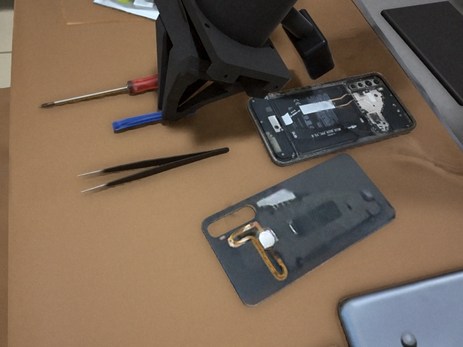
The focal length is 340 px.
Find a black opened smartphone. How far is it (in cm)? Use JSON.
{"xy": [366, 120], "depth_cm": 32.8}
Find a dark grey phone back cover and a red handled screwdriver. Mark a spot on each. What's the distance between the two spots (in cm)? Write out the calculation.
Dark grey phone back cover: pixel (254, 262), depth: about 24.7 cm
Red handled screwdriver: pixel (140, 82), depth: about 30.1 cm
Difference in the image plane: about 17.5 cm
Depth difference = 30.1 - 24.7 = 5.4 cm
Total distance = sqrt(difference in the image plane^2 + depth difference^2) = sqrt(17.5^2 + 5.4^2) = 18.3 cm
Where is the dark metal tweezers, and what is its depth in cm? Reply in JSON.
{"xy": [177, 160], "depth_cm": 27.8}
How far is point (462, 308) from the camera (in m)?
0.248
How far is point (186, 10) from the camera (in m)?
0.222
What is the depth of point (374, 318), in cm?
23.4
